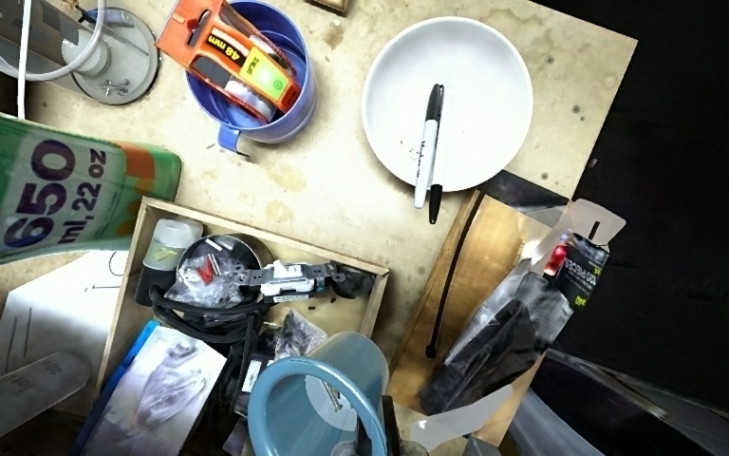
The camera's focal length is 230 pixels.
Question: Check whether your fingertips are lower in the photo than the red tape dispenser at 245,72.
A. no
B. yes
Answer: B

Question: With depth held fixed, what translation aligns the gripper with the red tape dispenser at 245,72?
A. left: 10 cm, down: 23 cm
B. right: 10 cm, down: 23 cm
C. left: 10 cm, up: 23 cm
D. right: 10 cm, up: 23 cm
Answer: C

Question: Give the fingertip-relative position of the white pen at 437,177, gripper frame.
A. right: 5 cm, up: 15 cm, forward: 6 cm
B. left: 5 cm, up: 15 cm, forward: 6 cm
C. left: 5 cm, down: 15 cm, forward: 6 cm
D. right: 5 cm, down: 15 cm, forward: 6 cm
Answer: A

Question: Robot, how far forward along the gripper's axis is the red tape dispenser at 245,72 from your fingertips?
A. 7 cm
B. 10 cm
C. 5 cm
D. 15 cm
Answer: C

